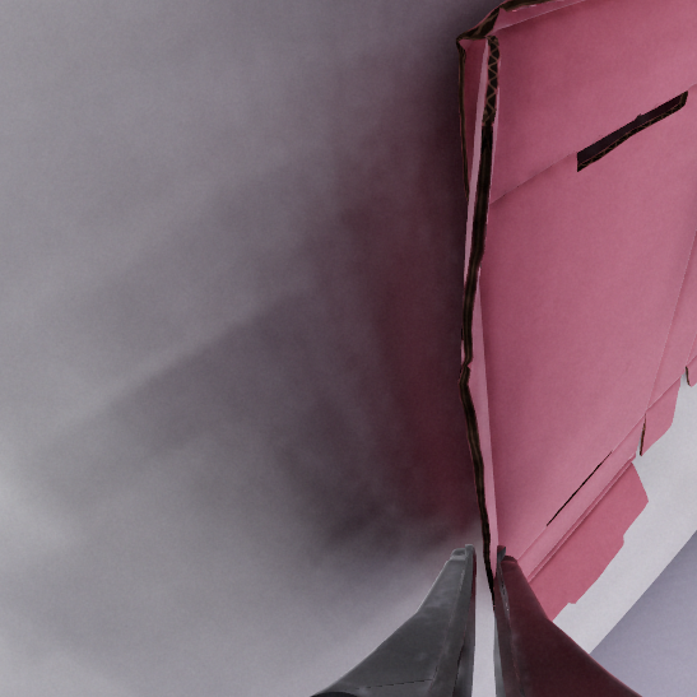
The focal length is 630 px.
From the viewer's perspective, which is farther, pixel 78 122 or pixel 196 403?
pixel 196 403

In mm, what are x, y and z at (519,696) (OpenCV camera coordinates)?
(19, 41, 64)

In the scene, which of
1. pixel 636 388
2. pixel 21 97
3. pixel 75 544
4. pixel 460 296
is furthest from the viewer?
pixel 636 388

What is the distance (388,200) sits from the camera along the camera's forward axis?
0.251ft

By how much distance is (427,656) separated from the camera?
0.257 ft

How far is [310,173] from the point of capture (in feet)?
0.221

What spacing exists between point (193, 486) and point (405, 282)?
0.039 meters

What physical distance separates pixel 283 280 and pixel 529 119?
0.117 ft

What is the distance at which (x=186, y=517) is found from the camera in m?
0.081

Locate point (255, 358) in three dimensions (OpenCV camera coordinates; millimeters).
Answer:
(-11, 1, 76)

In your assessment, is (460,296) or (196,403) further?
(460,296)

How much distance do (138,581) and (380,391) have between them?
4.5 centimetres

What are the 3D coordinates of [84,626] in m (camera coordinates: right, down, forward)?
(-0.038, 0.035, 0.076)

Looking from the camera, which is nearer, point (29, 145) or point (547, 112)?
point (29, 145)

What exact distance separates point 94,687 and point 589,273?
10.8cm

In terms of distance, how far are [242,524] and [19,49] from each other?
0.225 feet

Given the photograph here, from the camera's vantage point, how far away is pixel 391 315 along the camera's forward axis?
0.289 ft

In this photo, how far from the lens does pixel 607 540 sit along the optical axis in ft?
0.677

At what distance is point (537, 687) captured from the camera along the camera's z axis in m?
0.068

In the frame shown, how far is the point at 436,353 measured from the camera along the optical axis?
10.0 cm

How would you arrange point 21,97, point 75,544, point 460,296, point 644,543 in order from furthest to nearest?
point 644,543, point 460,296, point 75,544, point 21,97

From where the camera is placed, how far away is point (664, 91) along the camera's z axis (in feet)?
0.294
